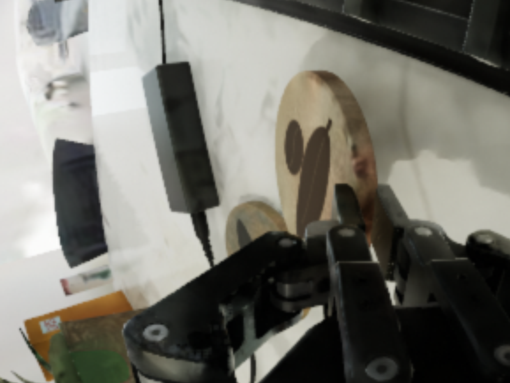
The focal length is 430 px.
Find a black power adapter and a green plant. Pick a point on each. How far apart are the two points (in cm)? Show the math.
Black power adapter: pixel (168, 135), depth ~ 34.2 cm
Green plant: pixel (96, 373), depth ~ 50.8 cm
Gap in the image plane ~ 35.8 cm
Depth gap = 50.8 - 34.2 = 16.6 cm
Straight-line distance = sqrt(gap in the image plane**2 + depth gap**2) = sqrt(35.8**2 + 16.6**2) = 39.5 cm
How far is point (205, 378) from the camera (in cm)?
7.8
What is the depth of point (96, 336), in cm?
56.2
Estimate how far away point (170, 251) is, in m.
0.495
